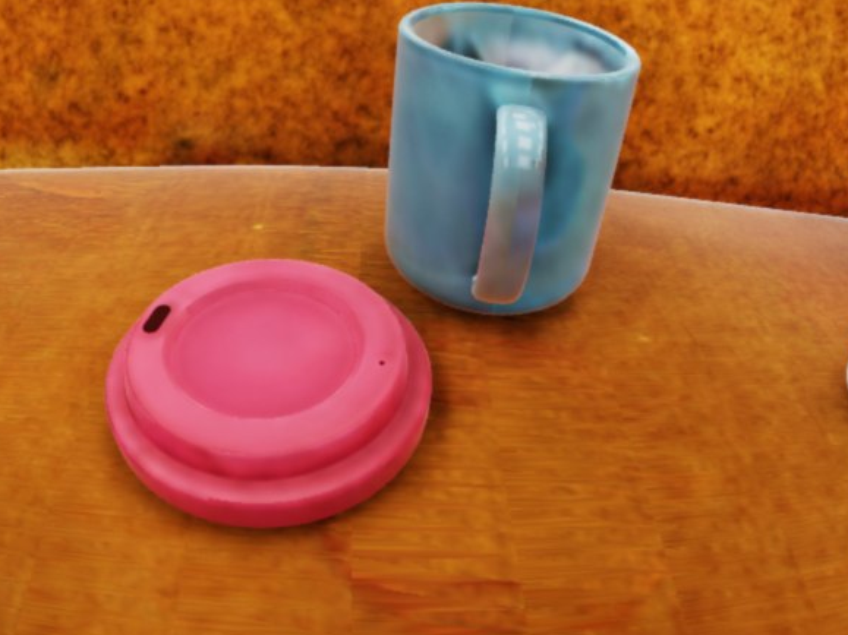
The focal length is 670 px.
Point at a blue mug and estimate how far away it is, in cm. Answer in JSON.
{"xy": [558, 113], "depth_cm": 18.1}
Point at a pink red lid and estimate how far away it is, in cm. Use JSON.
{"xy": [257, 438], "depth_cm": 15.2}
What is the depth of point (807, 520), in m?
0.178
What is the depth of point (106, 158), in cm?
34.6
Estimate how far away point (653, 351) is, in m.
0.231
